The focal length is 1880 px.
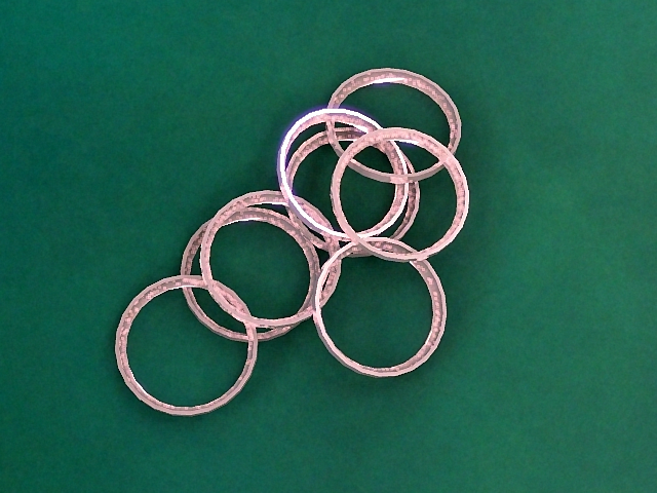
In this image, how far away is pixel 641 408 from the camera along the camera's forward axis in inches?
16.64

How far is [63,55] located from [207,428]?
0.096 metres

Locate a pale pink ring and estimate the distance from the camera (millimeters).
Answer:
(428, 345), 423 millimeters

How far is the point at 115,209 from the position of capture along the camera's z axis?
431 millimetres

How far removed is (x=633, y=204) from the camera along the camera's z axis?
439 millimetres

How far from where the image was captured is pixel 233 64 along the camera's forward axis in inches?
17.51

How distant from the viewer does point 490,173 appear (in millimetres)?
439

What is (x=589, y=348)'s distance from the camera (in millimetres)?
427

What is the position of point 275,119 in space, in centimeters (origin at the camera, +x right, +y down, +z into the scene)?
(-1.2, -3.0, 44.1)

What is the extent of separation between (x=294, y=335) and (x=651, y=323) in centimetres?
8.2

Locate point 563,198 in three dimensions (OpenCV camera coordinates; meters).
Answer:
(0.055, -0.011, 0.438)

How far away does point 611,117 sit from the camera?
1.463 feet

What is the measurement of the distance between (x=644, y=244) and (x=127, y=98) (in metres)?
0.125

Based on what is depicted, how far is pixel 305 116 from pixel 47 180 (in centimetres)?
6.1

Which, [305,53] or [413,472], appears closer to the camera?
[413,472]

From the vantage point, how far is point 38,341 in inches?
16.51
